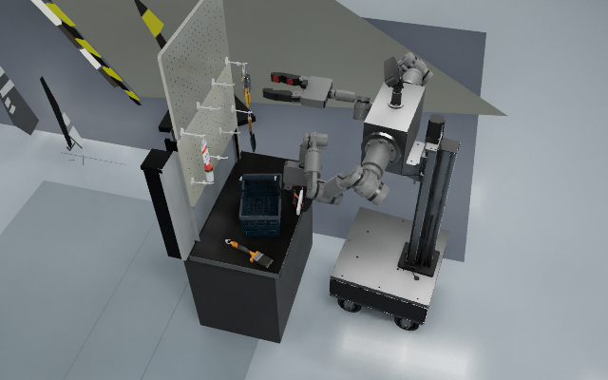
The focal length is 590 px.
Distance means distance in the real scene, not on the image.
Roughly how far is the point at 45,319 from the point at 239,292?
4.063ft

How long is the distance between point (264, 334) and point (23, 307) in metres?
1.431

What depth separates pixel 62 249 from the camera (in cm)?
371.3

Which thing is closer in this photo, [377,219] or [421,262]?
[421,262]

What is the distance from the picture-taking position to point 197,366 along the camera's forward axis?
10.329 ft

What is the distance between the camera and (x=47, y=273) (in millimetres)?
3587

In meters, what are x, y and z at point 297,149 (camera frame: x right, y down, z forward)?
(-0.045, -0.296, 4.333)

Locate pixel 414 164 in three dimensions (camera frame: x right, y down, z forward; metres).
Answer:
(0.478, -0.109, 2.554)

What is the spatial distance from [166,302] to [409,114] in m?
1.862

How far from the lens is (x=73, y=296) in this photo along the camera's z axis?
346.5cm

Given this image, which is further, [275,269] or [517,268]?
[517,268]

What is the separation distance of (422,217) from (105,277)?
195.9 cm

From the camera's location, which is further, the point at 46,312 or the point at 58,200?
the point at 58,200

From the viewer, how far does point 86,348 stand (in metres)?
3.231

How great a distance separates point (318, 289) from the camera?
3480 mm

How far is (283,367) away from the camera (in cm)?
313.9

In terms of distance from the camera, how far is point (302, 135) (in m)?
4.443

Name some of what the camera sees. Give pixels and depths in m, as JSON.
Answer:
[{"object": "dark blue crate", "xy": [243, 193], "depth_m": 2.886}]
